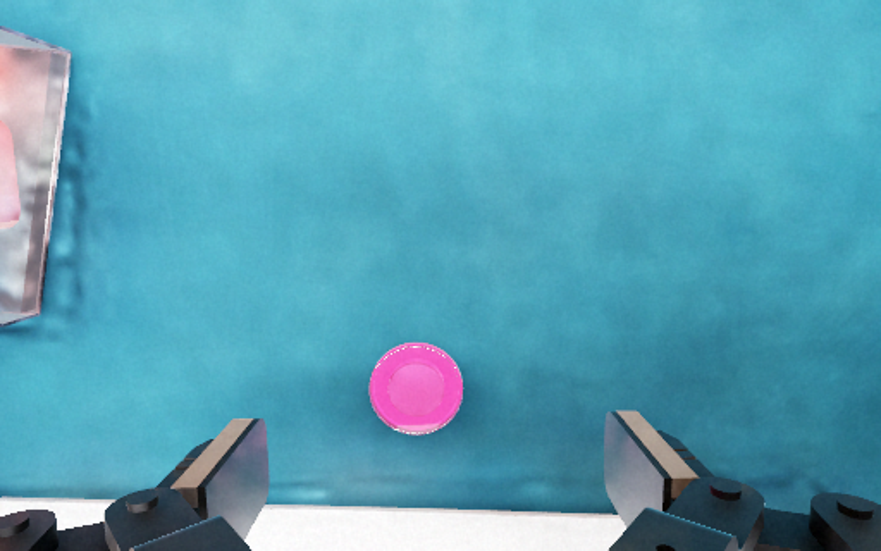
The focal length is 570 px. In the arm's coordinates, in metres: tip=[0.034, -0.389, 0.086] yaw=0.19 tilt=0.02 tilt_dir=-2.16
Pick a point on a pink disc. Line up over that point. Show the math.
Pink disc: at (408, 371)
Going straight down, the gripper lands at: (437, 399)
Offset right in the image: about -0.008 m
Offset up in the image: about 0.010 m
Image right, in the arm's axes = (cos(yaw), sin(yaw)) = (cos(0.19), sin(0.19)) = (0.982, 0.189)
Image up, in the arm's axes = (-sin(yaw), cos(yaw)) = (-0.189, 0.982)
Move = offset right * image right + offset up * image up = -0.008 * (0.982, 0.189) + 0.010 * (-0.189, 0.982) = (-0.010, 0.008) m
Target = tip + move = (0.034, -0.389) + (-0.010, 0.008) = (0.024, -0.381) m
Distance to move = sqrt((-0.010)^2 + 0.008^2) = 0.013 m
Lined up before the move (within 0.02 m)? 0.013 < 0.02, so yes
